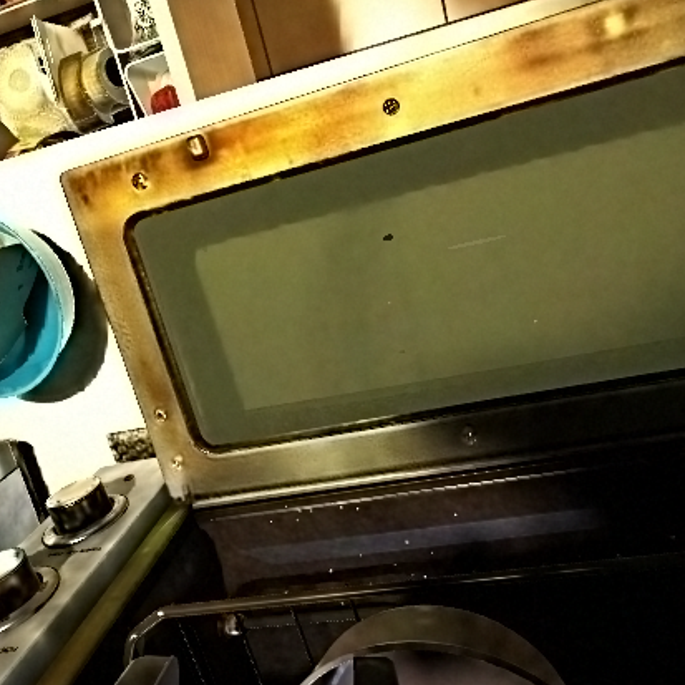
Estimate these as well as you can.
- which of the point at (292,10) and the point at (322,75) does the camera see from farther away
[A] the point at (322,75) [B] the point at (292,10)
- [B] the point at (292,10)
- which of the point at (352,629) and the point at (45,319) does the camera see from farther away
[A] the point at (352,629) [B] the point at (45,319)
- [B] the point at (45,319)
- which of the point at (367,29) and the point at (151,360) does the camera see from farther away
[A] the point at (151,360) [B] the point at (367,29)
- [B] the point at (367,29)
- Depth estimate for the point at (375,438), please.
[A] 9.3 centimetres [B] 31.8 centimetres [C] 21.1 centimetres [D] 14.0 centimetres
- [B] 31.8 centimetres
- How much distance lies between the point at (292,10) and the point at (352,629), point to point?
[A] 57.4 centimetres [B] 119.5 centimetres [C] 248.8 centimetres [D] 518.1 centimetres
- [B] 119.5 centimetres
